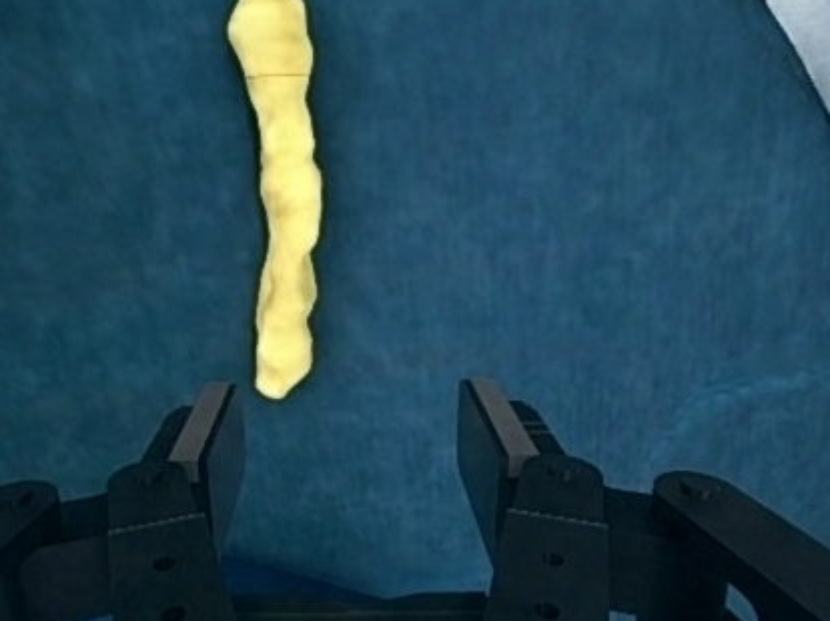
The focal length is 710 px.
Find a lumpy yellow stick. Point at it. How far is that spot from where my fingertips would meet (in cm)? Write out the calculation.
Where the fingertips would meet: at (351, 431), depth: about 15.2 cm
Lumpy yellow stick: at (281, 363), depth: about 25.2 cm
Forward = object depth - fingertip depth = 25.2 - 15.2 = 10.0 cm
Right of the fingertips: about -2.2 cm
Down from the fingertips: about -0.9 cm
Distance = sqrt(forward^2 + right^2 + down^2) = sqrt(10.0^2 + (-2.2)^2 + (-0.9)^2) = 10.3 cm
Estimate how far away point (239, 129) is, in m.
0.242
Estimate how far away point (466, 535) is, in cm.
29.5
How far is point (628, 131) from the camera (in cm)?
25.8
